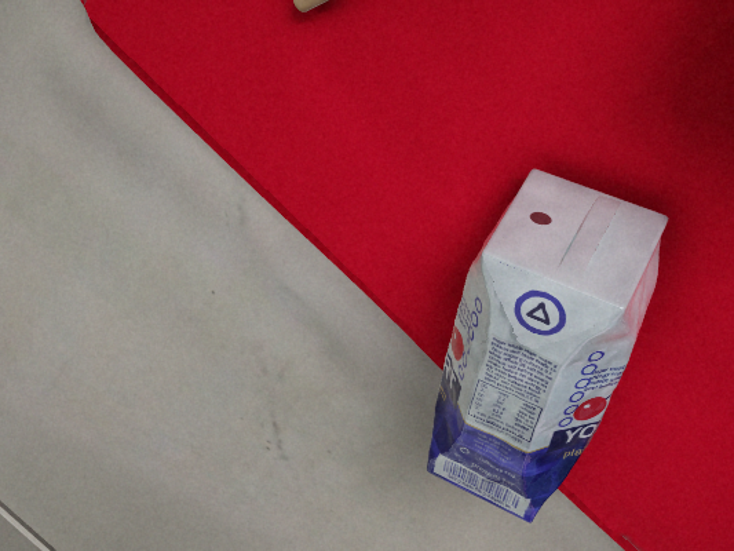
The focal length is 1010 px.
Query: How far are the spot at pixel [276, 396] and the spot at pixel [121, 528] from each other? Report lengths in centimeters.
Result: Going straight from the spot at pixel [276, 396] to the spot at pixel [121, 528] covers 19.8cm.
Query: How far are the spot at pixel [675, 496] and the spot at pixel [700, 11] from each other? Report lengths in centimeters.
Result: Going straight from the spot at pixel [675, 496] to the spot at pixel [700, 11] covers 17.4cm.
Query: How far are the spot at pixel [442, 506] and the spot at pixel [108, 433] from each other? Report lengths in centimeters.
Result: Going straight from the spot at pixel [442, 506] to the spot at pixel [108, 433] covers 19.4cm.
Query: The spot at pixel [276, 396] — depth? Report lengths in centimeters.
Result: The distance from the camera to the spot at pixel [276, 396] is 43.6cm.
Query: For this image, determine the depth of the spot at pixel [442, 506]. Report lengths in centimeters.
Result: Looking through the camera, the spot at pixel [442, 506] is about 42.4cm away.
Query: What is the depth value of the spot at pixel [675, 496]? Report lengths in centimeters.
Result: The camera sees the spot at pixel [675, 496] at a depth of 35.1cm.
Query: Camera-to-spot at pixel [309, 386] range? Report lengths in centimeters.
Result: From where the picture was taken, the spot at pixel [309, 386] is about 42.1cm away.
